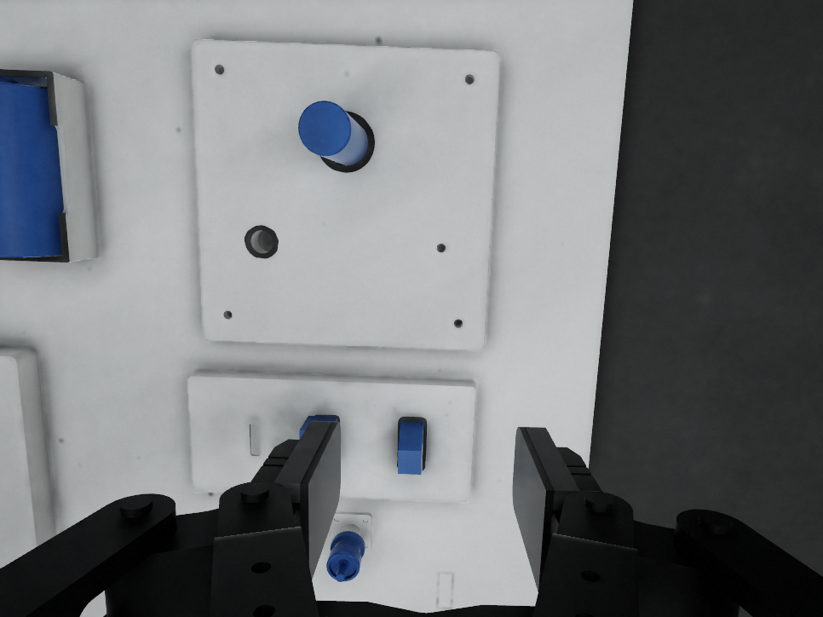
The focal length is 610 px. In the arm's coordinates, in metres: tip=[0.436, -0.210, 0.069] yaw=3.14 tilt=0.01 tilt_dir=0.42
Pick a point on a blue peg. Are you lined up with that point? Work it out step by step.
Blue peg: pixel (342, 143)
Where the gripper would land: (432, 359)
Offset right in the picture ~ -0.029 m
Offset up in the picture ~ 0.080 m
Picture right, in the arm's axes = (cos(yaw), sin(yaw)) = (cos(3.14), sin(3.14)) = (-1.000, 0.002)
Picture up, in the arm's axes = (-sin(yaw), cos(yaw)) = (-0.002, -1.000)
Move = offset right * picture right + offset up * picture up = -0.029 * (-1.000, 0.002) + 0.080 * (-0.002, -1.000) = (0.029, -0.080) m
New position = tip + move = (0.436, -0.210) + (0.029, -0.080) = (0.465, -0.290) m
Distance to move = sqrt(0.029**2 + (-0.080)**2) = 0.085 m
Lined up (within 0.02 m)? 0.085 >= 0.02, so no
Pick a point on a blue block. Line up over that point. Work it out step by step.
Blue block: pixel (408, 463)
Where the gripper would land: (432, 359)
Offset right in the picture ~ -0.007 m
Offset up in the picture ~ -0.035 m
Picture right, in the arm's axes = (cos(yaw), sin(yaw)) = (cos(3.14), sin(3.14)) = (-1.000, 0.002)
Picture up, in the arm's axes = (-sin(yaw), cos(yaw)) = (-0.002, -1.000)
Move = offset right * picture right + offset up * picture up = -0.007 * (-1.000, 0.002) + (-0.035) * (-0.002, -1.000) = (0.007, 0.035) m
New position = tip + move = (0.436, -0.210) + (0.007, 0.035) = (0.443, -0.175) m
Distance to move = sqrt(0.007**2 + 0.035**2) = 0.036 m
Lined up before the move (within 0.02 m)? 0.036 >= 0.02, so no
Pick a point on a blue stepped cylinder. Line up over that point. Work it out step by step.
Blue stepped cylinder: pixel (341, 562)
Where the gripper would land: (432, 359)
Offset right in the picture ~ -0.033 m
Offset up in the picture ~ -0.077 m
Picture right, in the arm's axes = (cos(yaw), sin(yaw)) = (cos(3.14), sin(3.14)) = (-1.000, 0.002)
Picture up, in the arm's axes = (-sin(yaw), cos(yaw)) = (-0.002, -1.000)
Move = offset right * picture right + offset up * picture up = -0.033 * (-1.000, 0.002) + (-0.077) * (-0.002, -1.000) = (0.033, 0.077) m
New position = tip + move = (0.436, -0.210) + (0.033, 0.077) = (0.469, -0.133) m
Distance to move = sqrt(0.033**2 + 0.077**2) = 0.084 m
Lined up before the move (within 0.02 m)? 0.084 >= 0.02, so no
